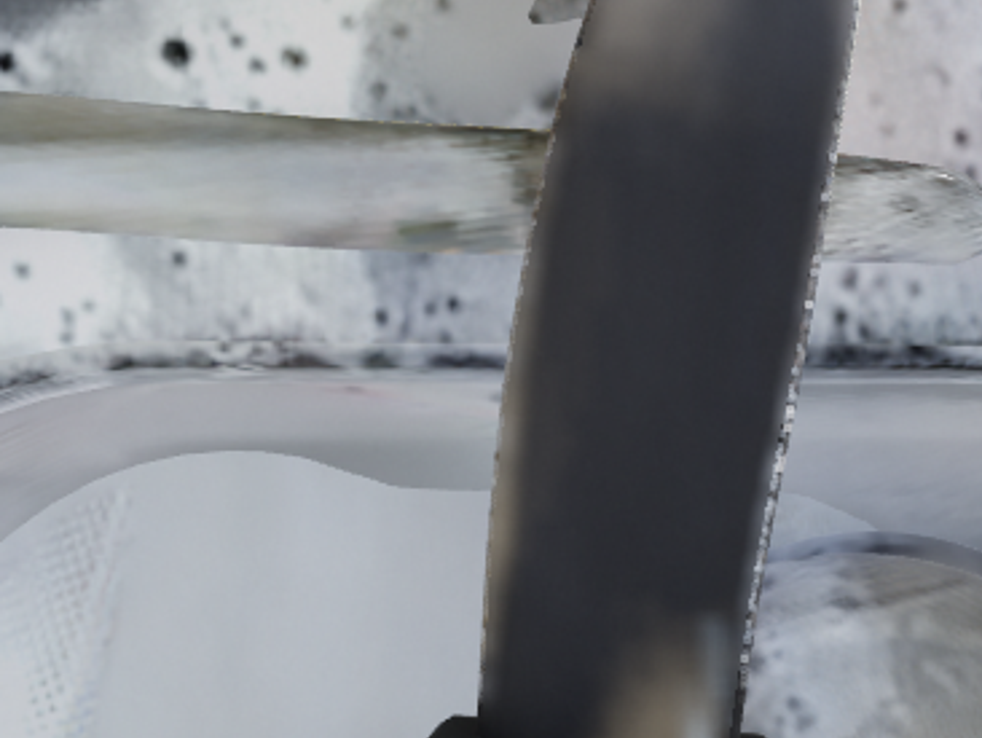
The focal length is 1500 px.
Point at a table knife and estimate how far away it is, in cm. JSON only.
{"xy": [656, 336], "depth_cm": 8.6}
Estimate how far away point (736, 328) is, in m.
0.086
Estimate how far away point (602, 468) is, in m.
0.090
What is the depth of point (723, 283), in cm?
8.5
